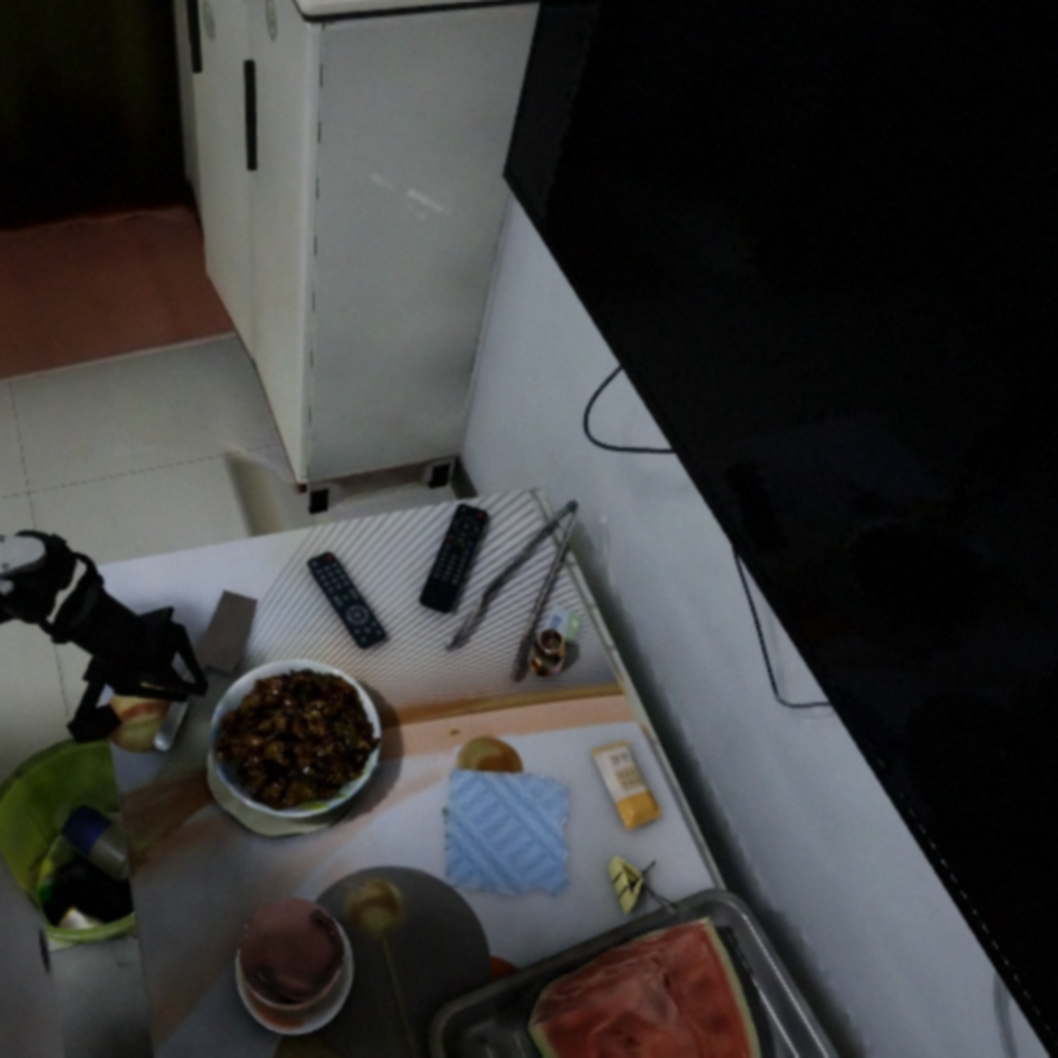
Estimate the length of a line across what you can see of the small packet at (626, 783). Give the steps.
Physical span: about 9.1 cm
Edges: (609, 745), (644, 821)
Span in the image = sqrt((644 - 609)^2 + (821 - 745)^2) = 84 px
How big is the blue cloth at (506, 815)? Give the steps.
Physical span: about 13.0 cm
Edges: (503, 893), (508, 773)
Span in the image = sqrt((508 - 503)^2 + (893 - 773)^2) = 120 px
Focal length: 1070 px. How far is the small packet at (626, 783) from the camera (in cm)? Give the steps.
Depth = focal length * physical span / span in the image = 1070 * 9.1 / 84 = 115.9 cm
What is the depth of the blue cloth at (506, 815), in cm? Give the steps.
Depth = focal length * physical span / span in the image = 1070 * 13.0 / 120 = 115.9 cm
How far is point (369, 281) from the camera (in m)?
1.64
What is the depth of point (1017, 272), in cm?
65.3
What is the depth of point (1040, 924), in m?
0.74
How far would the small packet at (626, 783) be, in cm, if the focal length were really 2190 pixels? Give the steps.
Depth = focal length * physical span / span in the image = 2190 * 9.1 / 84 = 237.2 cm
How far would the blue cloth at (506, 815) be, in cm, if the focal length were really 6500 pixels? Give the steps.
Depth = focal length * physical span / span in the image = 6500 * 13.0 / 120 = 704.2 cm
